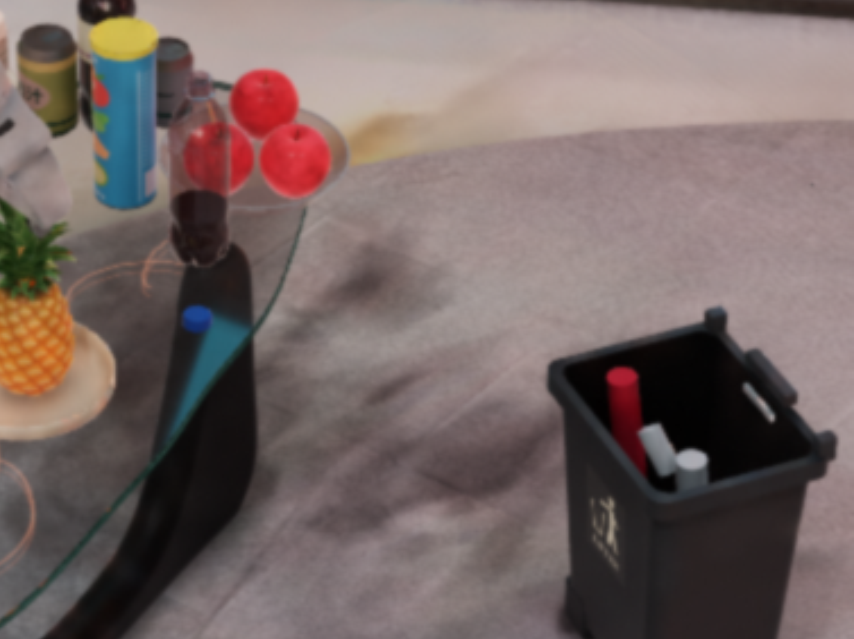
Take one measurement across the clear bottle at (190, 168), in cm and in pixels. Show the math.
True size ≈ 6.4 cm
Opposite edges: (168, 168), (231, 168)
Apparent size = 231 - 168 = 63 px
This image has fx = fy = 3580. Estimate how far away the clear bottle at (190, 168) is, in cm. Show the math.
Distance = focal length * true size / apparent size = 3580 * 6.4 / 63 = 363.7 cm
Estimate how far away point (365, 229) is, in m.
4.484
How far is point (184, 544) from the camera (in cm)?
390.0
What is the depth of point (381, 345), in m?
4.284
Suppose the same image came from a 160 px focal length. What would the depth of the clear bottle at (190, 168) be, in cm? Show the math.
Distance = focal length * true size / apparent size = 160 * 6.4 / 63 = 16.3 cm
